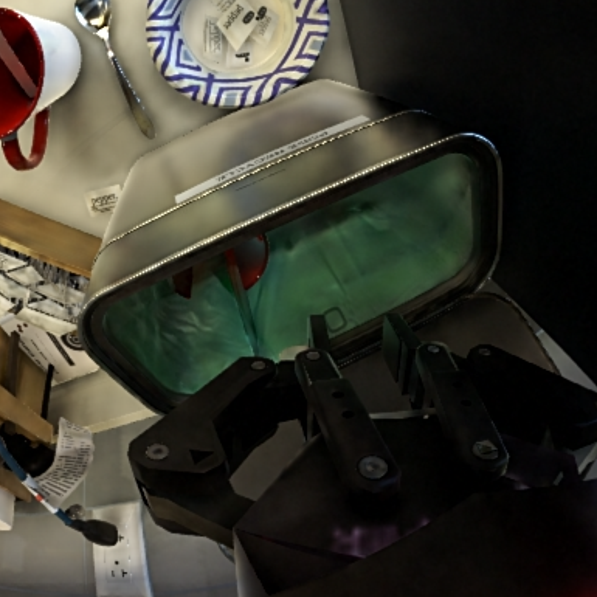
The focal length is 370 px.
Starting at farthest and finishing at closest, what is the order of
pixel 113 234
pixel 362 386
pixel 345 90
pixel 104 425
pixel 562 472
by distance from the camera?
pixel 104 425 > pixel 345 90 > pixel 362 386 > pixel 113 234 > pixel 562 472

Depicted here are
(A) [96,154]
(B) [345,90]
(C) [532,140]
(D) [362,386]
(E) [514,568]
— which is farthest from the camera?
(A) [96,154]

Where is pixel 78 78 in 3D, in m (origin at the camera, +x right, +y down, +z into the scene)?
(-0.202, -0.187, 0.242)

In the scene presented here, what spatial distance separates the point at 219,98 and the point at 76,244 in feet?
0.656

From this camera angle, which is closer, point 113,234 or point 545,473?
point 545,473

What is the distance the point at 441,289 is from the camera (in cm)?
22.8

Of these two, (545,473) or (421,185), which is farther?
(421,185)

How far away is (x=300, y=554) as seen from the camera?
0.051 m

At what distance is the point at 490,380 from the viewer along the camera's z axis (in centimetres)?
11.6

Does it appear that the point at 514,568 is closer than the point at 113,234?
Yes

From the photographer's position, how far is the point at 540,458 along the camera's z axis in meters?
0.071

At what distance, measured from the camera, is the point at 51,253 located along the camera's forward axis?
0.285m

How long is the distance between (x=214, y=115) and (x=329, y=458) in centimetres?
31.5

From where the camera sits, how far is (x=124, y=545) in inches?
11.10

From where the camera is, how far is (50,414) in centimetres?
42.3

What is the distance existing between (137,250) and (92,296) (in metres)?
0.032

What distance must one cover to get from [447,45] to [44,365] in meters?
0.579

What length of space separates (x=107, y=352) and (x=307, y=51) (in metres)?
0.271

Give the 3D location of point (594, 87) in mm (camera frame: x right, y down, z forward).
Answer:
(119, -79, 93)

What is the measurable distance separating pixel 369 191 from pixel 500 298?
0.166 metres

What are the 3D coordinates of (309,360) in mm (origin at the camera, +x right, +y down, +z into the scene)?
(3, 20, 120)

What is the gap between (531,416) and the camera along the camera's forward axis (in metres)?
0.106

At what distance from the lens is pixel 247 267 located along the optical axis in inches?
11.95
